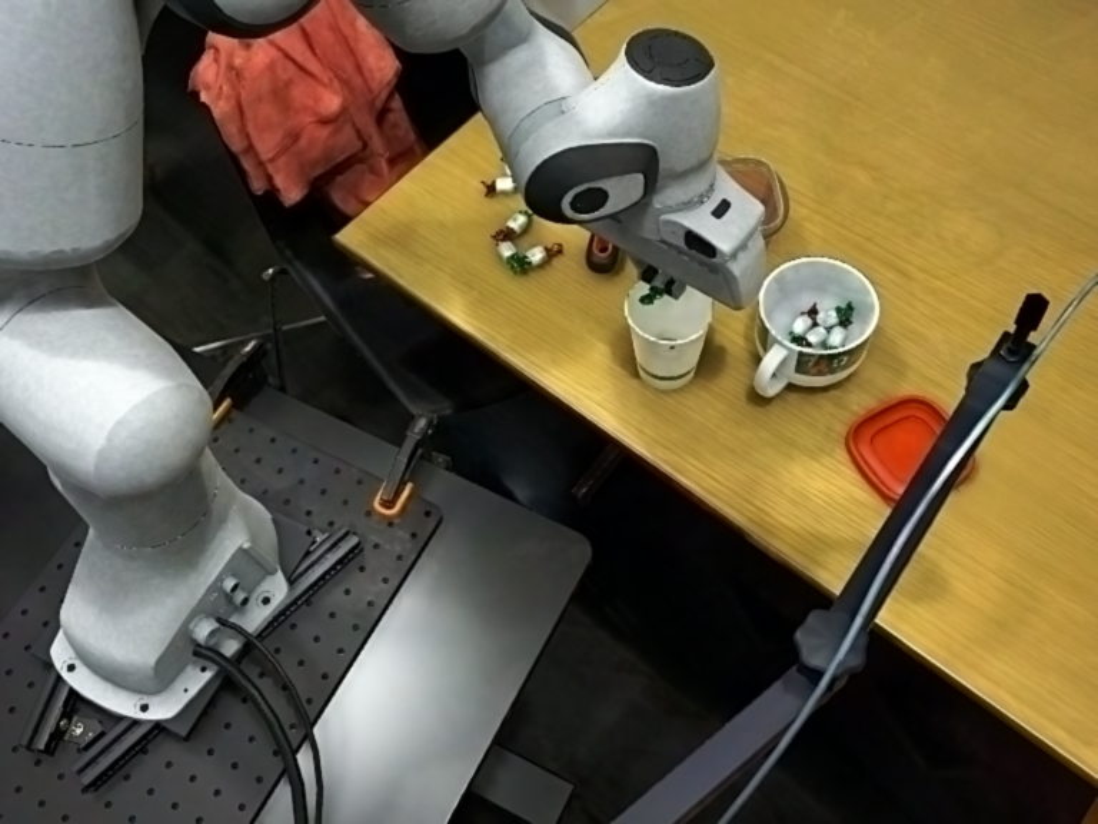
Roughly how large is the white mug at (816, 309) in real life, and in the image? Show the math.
True size ≈ 13.4 cm
Endpoints: (815, 386), (818, 256)
Apparent size = √((818 - 815)² + (386 - 256)²) = 130 px
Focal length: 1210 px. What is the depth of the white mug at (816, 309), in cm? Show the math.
Depth = focal length × true size / apparent size = 1210 × 13.4 / 130 = 124.7 cm
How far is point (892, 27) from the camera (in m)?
1.542
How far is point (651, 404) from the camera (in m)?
1.276
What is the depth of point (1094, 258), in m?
1.341
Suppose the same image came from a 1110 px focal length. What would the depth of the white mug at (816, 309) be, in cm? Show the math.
Depth = focal length × true size / apparent size = 1110 × 13.4 / 130 = 114.4 cm
